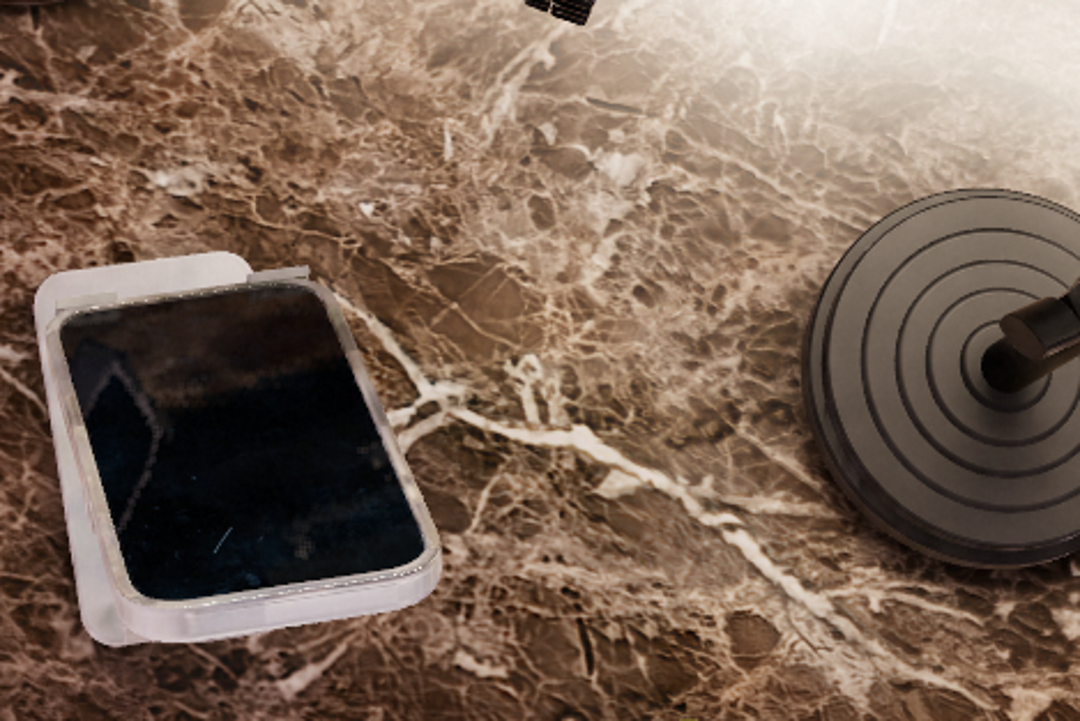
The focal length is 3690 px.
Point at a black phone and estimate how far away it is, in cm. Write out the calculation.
Pixel: (208, 533)
Endpoints: (83, 497), (386, 419)
Size in the image = sqrt((386 - 83)^2 + (497 - 419)^2) = 313 px
Real size: about 7.9 cm
Depth = focal length * real size / size in the image = 3690 * 7.9 / 313 = 93.1 cm
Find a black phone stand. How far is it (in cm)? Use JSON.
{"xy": [940, 351], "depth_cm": 108.7}
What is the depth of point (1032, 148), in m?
1.13
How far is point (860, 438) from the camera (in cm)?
108.1
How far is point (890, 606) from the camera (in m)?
1.09
